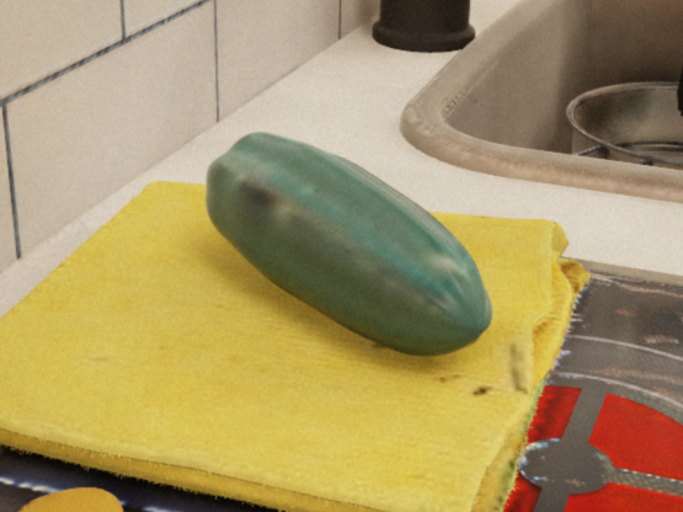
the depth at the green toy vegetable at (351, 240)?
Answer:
21.1 cm
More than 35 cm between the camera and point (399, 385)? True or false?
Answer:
False
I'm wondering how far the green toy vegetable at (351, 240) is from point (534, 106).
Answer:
29.3 cm
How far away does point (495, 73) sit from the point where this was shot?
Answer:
42.5 cm
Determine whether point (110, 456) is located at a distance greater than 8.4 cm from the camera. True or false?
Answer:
True
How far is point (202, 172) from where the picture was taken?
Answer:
32.7 cm
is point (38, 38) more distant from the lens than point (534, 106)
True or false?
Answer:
False
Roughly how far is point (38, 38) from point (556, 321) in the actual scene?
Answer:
12.5 cm
